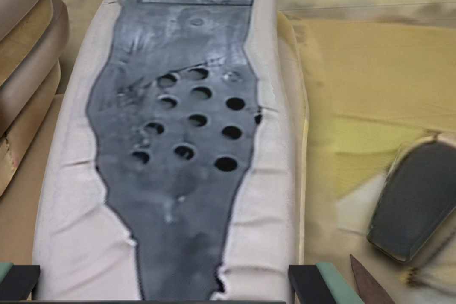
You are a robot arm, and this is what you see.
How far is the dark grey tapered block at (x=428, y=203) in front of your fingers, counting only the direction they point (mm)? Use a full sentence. Along where the gripper points, the separation between its tips and the dark grey tapered block at (x=428, y=203) is 66 millimeters.
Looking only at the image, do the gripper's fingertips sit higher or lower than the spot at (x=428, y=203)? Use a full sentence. In the image, the gripper's fingertips appear lower than the spot at (x=428, y=203).
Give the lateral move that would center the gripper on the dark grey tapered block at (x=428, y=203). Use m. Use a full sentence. The side-to-side move that centers the gripper on the dark grey tapered block at (x=428, y=203) is 0.107 meters right.
